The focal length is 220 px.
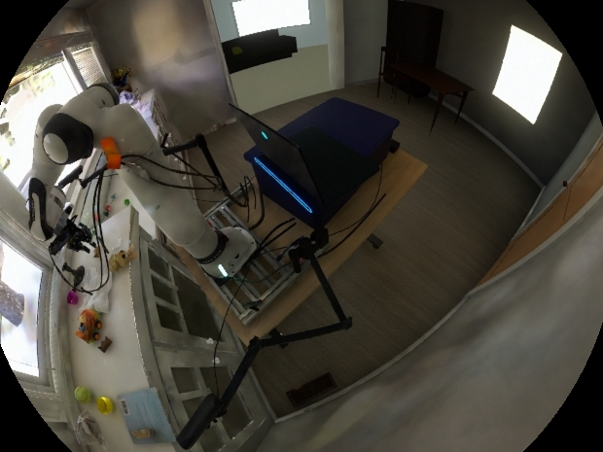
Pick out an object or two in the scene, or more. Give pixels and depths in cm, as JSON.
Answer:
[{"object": "orange toy car", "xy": [93, 321], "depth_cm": 44.7}, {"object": "book", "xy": [140, 404], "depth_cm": 33.9}, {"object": "yellow toy", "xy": [124, 256], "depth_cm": 57.6}]

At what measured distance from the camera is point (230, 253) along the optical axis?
71.5 cm

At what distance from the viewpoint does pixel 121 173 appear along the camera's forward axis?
1.086 feet

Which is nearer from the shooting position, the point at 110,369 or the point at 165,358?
the point at 110,369

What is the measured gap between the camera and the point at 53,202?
1.158 ft

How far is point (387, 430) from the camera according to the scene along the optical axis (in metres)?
0.43

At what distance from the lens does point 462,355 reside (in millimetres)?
592

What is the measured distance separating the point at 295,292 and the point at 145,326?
531mm

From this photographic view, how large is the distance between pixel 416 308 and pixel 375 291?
1.164 ft

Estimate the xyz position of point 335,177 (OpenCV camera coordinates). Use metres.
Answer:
(0.108, -0.156, 0.691)

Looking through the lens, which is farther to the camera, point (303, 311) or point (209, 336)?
point (303, 311)

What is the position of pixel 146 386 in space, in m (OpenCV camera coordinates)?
(-0.422, 0.442, 0.384)

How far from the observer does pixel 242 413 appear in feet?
2.65

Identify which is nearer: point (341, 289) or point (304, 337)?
point (304, 337)

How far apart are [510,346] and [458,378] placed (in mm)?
194

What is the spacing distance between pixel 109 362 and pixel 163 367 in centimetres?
19.1

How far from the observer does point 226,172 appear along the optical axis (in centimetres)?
237.9

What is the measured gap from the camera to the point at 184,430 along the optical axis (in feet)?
0.88
